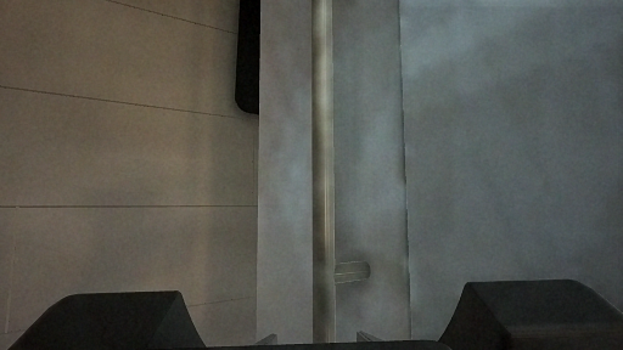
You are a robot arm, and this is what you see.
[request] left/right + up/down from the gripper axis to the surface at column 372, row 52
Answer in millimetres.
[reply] Move the gripper 35 millimetres to the right and 126 millimetres up.
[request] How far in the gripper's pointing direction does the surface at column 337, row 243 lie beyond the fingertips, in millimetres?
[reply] Looks like 68 millimetres.
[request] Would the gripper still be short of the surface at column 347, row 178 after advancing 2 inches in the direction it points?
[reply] Yes.
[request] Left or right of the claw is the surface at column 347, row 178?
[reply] right
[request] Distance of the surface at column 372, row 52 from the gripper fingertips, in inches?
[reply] About 6.2 inches straight-line.
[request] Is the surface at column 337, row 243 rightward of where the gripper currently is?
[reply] Yes.
